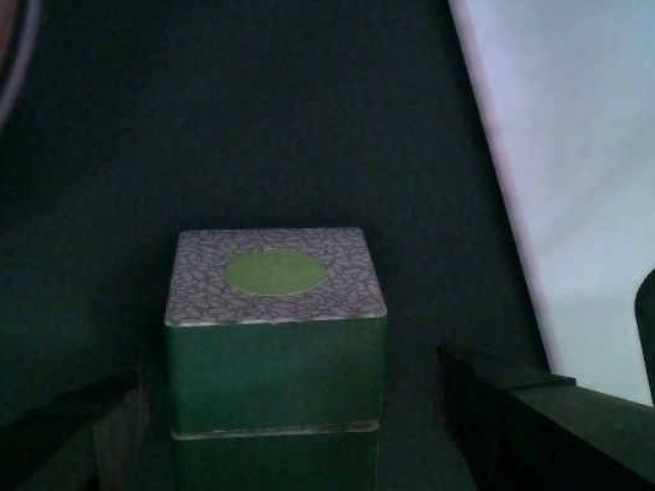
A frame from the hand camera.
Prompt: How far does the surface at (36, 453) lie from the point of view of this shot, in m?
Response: 0.099 m.

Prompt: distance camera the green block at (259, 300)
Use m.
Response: 0.130 m.

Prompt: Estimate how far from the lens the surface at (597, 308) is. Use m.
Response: 0.167 m.

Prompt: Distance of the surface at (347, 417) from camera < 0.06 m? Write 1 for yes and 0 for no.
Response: 0

